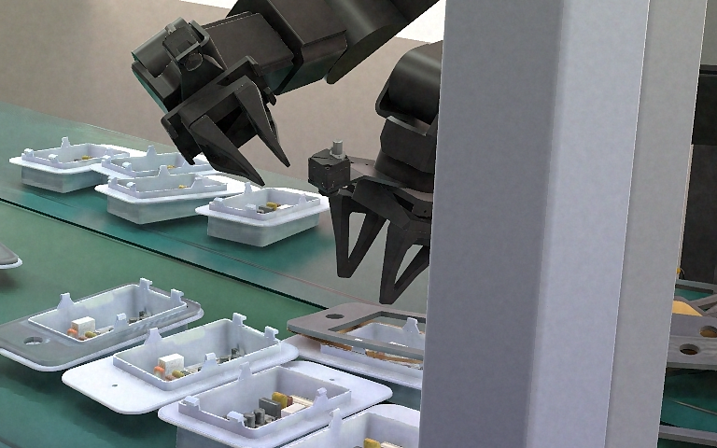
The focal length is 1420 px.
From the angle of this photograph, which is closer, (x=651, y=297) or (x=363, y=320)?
(x=651, y=297)

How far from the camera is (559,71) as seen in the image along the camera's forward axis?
514 mm

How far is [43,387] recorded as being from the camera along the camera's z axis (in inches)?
45.27

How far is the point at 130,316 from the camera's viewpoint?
1.29 metres

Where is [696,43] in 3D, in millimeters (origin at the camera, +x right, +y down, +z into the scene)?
(144, -77, 607)

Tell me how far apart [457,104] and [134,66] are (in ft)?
2.74

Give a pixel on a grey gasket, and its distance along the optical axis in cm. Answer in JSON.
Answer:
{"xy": [353, 314], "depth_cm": 123.2}

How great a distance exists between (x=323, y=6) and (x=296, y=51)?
7.8cm

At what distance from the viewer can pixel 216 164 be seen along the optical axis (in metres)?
1.30

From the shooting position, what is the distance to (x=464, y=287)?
1.838 feet

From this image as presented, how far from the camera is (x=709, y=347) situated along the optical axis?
3.886 feet

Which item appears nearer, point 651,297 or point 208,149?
point 651,297

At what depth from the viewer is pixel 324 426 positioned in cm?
106.4

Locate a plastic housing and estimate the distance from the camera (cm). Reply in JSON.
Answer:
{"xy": [148, 193], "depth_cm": 158.2}

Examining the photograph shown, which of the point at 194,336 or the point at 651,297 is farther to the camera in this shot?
the point at 194,336

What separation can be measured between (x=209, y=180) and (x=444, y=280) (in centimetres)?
113.1

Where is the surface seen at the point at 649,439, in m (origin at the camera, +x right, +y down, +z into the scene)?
(0.134, 0.099, 0.655)

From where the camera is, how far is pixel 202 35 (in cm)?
133.2

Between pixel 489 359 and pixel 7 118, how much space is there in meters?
1.67
